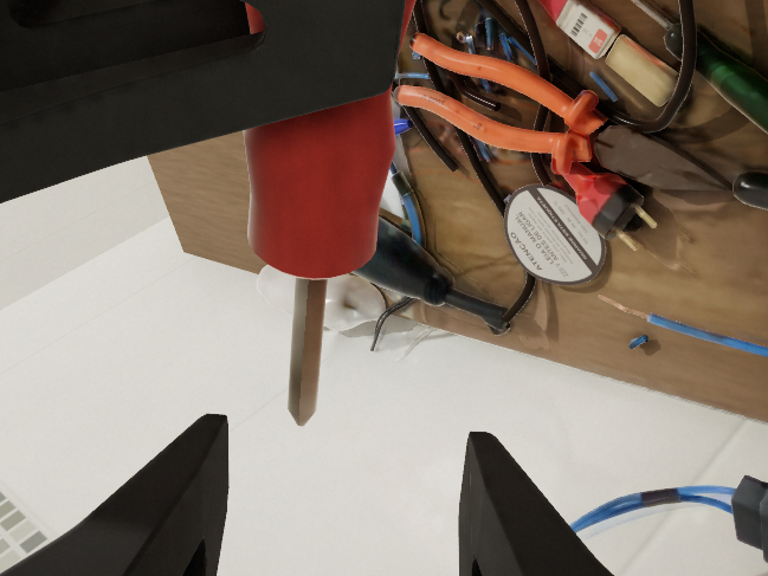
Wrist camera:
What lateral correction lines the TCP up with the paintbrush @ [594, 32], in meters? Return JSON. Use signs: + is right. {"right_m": 0.115}
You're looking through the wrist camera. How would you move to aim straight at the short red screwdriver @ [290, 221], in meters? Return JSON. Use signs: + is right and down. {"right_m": -0.008, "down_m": -0.025}
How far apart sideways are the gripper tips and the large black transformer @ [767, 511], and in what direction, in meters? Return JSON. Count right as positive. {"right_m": 0.172}
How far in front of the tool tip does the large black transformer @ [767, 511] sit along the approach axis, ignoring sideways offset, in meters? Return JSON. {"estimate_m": 0.220}
